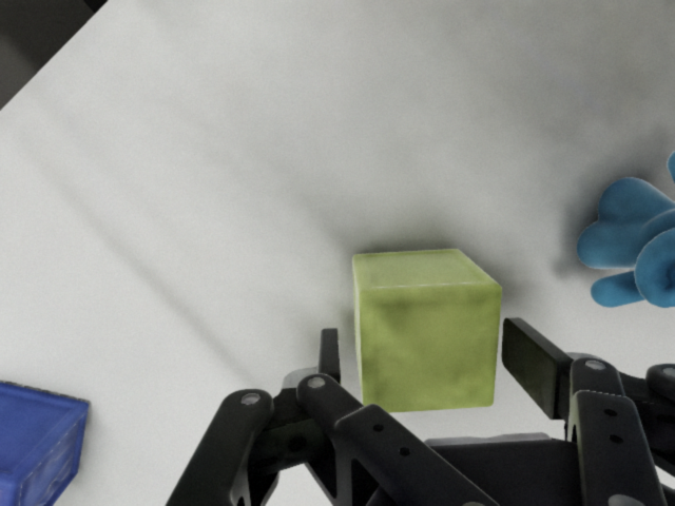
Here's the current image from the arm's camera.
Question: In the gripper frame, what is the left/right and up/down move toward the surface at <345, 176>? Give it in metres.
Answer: Left by 0.030 meters, up by 0.066 meters

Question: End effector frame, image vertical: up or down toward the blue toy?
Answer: Up

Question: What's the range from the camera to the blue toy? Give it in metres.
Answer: 0.168 meters

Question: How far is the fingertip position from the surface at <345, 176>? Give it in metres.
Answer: 0.081 meters

